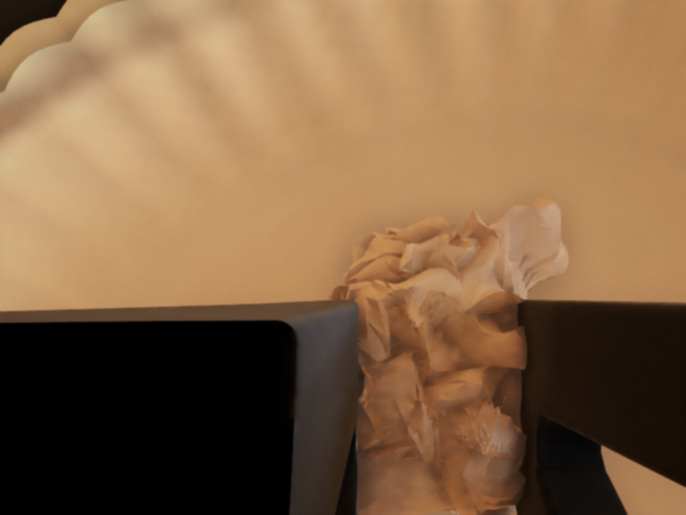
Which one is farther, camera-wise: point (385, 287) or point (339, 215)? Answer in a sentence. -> Point (339, 215) is the more distant one.
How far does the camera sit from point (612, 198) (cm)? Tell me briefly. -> Approximately 10.4 cm.
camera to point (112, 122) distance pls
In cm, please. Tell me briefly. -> Depth: 9.7 cm.
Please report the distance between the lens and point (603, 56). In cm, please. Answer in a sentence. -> It's 10.5 cm away.
